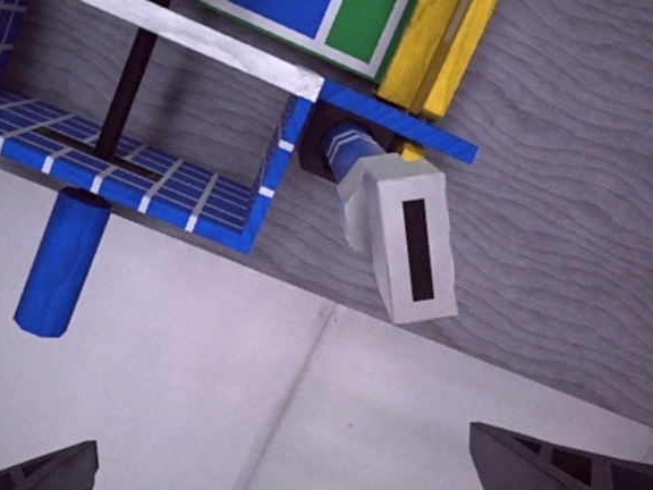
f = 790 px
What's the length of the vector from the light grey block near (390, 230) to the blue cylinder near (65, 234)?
13.0 centimeters

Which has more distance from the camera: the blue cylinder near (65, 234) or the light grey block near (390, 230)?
the blue cylinder

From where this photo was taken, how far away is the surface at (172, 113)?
25.1 centimeters

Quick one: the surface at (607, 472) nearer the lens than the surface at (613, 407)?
yes

